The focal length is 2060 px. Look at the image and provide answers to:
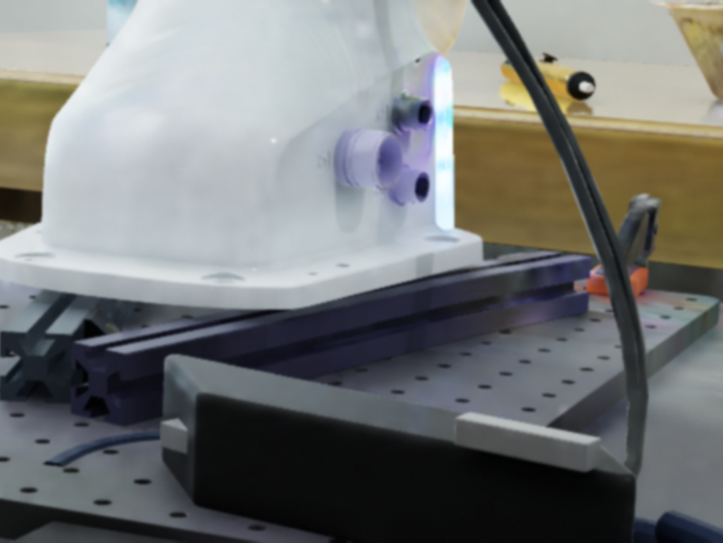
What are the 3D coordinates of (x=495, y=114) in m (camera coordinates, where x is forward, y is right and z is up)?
(1.253, 0.082, 0.095)

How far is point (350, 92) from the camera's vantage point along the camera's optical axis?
81.0 centimetres

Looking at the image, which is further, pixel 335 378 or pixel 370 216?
pixel 370 216

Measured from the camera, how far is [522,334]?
878mm

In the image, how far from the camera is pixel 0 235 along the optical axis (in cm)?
113.5

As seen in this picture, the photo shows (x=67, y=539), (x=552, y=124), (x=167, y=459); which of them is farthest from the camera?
(x=552, y=124)

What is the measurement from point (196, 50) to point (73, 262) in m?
0.10

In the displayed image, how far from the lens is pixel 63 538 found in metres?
0.59

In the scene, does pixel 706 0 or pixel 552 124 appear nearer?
pixel 552 124

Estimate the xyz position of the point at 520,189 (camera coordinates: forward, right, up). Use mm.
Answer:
(1249, 96, 50)

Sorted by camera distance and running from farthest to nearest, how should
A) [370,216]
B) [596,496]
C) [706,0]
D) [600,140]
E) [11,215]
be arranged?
[11,215] → [706,0] → [600,140] → [370,216] → [596,496]

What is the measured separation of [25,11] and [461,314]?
1332 millimetres

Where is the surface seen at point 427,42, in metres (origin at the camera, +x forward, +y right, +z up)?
(0.866, 0.028, 0.096)

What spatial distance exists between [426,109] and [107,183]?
0.14 meters

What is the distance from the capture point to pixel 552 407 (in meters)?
0.75

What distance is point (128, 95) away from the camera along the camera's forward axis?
79.3 centimetres

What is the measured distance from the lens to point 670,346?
2.924ft

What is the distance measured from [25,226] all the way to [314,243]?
0.41 m

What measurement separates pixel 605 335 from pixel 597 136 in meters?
0.36

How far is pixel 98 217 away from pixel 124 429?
0.382ft

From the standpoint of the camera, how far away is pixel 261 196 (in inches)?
30.25

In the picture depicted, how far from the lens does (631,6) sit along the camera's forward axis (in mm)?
1795

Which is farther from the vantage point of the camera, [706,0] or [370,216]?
[706,0]
